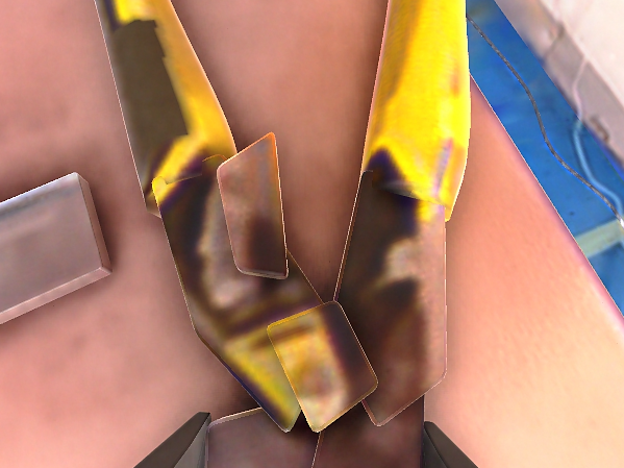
1. depth of the spot at (545, 365)
about 126 mm
2. Work out how far the steel try square at (27, 252) is from the camera's viewpoint.
about 126 mm
3. How far off is the spot at (119, 263) from whoever took this picture?
about 133 mm
4. Distance of the spot at (567, 402) from the lens?
about 123 mm
5. depth from camera for the spot at (102, 348)
about 126 mm
